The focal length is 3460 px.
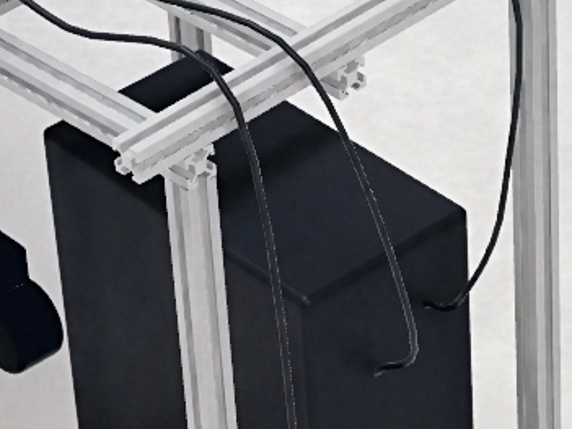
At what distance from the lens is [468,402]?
6.975 ft

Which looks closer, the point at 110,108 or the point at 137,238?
the point at 110,108

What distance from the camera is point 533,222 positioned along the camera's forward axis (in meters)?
2.040

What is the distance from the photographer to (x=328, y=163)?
2.088m

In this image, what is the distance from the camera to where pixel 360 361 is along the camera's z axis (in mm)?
2036

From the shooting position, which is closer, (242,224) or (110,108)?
(110,108)

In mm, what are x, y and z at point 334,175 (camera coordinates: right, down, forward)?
(29, -24, 2078)

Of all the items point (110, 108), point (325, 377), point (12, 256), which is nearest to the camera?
point (110, 108)

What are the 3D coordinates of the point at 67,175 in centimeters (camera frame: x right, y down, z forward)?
(-13.5, -2.4, 213.4)

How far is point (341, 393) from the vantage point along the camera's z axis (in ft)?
6.684

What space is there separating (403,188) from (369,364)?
0.355ft

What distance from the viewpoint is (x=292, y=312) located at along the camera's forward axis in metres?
1.994

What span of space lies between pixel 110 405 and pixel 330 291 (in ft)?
0.931

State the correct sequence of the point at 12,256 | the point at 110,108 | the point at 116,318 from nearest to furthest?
the point at 110,108 → the point at 116,318 → the point at 12,256

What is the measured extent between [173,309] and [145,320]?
1.55 inches

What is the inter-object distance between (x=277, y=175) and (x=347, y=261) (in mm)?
98

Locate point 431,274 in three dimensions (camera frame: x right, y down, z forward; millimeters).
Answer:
(86, 36, 2046)

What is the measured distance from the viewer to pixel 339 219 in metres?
2.042

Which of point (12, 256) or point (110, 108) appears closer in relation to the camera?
point (110, 108)

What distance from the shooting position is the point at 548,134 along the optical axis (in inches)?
79.27

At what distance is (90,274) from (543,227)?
0.992ft

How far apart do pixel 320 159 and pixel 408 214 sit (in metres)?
0.080

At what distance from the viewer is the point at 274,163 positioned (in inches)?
82.33
